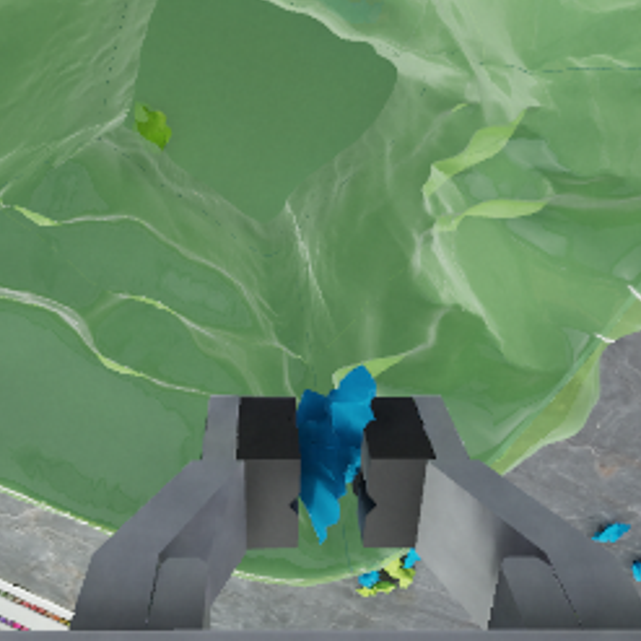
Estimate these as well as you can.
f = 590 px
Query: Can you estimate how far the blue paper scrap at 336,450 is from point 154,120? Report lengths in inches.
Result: Around 12.0 in.
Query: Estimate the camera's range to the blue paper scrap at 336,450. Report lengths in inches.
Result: Around 3.8 in.
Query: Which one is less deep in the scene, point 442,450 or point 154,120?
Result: Point 442,450.
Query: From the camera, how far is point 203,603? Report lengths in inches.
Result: Around 2.6 in.
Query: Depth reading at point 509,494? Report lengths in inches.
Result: Around 3.3 in.
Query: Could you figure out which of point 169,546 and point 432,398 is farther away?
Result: Point 432,398.
